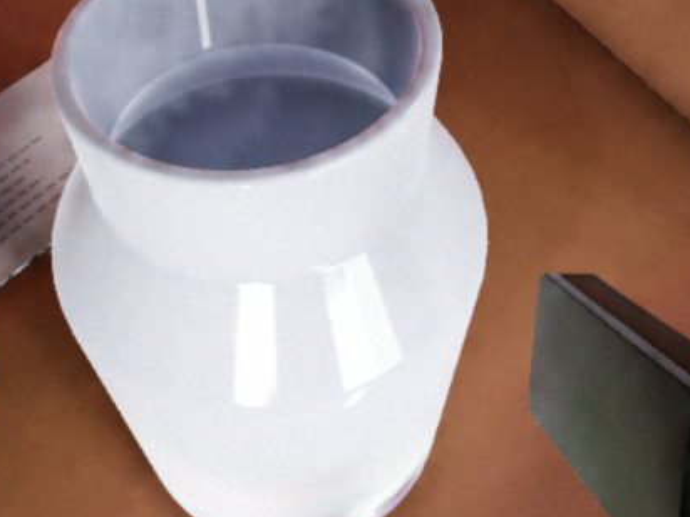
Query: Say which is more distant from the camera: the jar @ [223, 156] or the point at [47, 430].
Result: The point at [47, 430]
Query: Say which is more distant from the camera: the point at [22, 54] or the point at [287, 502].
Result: The point at [22, 54]
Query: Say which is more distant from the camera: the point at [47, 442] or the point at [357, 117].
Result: The point at [47, 442]
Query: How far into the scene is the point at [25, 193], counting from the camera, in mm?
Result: 274 millimeters
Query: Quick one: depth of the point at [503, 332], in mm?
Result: 247 millimeters
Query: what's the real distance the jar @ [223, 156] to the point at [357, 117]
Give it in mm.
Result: 38 millimeters
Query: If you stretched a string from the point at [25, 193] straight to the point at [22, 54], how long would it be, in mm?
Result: 88 millimeters
